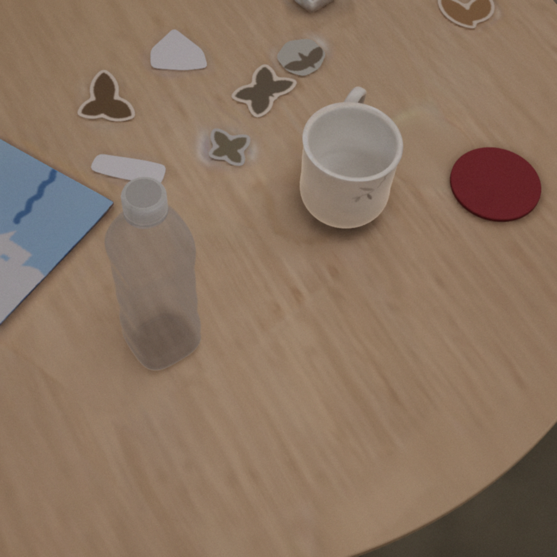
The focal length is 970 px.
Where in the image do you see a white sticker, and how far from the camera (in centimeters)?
(117, 163), 98.6 centimeters

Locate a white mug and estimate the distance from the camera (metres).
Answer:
[345,144], 0.950 metres

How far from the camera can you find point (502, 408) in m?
0.863

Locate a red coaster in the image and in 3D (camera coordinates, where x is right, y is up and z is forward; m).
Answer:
[508, 175], at (0.237, 0.106, 0.996)

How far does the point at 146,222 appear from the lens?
69.9 cm

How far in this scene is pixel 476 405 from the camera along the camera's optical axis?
33.99 inches

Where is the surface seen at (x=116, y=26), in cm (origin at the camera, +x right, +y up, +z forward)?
(-18.3, 28.4, 109.2)

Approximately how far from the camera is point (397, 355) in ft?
2.909

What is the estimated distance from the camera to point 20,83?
1.041 meters

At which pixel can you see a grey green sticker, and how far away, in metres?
[220, 151], 1.000 metres

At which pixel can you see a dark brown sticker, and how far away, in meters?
(105,90), 1.037 meters

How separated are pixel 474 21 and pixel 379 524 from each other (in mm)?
608

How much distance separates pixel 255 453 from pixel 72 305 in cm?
22.3

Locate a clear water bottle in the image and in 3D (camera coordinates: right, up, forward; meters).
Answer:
[149,261], at (-0.096, 0.013, 0.722)

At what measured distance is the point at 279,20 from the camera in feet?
3.634

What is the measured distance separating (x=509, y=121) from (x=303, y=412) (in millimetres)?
412

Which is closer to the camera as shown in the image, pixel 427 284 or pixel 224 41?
pixel 427 284

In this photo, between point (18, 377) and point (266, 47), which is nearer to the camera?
point (18, 377)

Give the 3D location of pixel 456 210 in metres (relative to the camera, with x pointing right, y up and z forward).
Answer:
(0.180, 0.069, 0.976)

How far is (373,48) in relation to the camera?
42.94 inches

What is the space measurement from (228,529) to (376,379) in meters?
0.190

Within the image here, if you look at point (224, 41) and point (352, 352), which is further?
point (224, 41)

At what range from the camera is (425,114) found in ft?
3.419
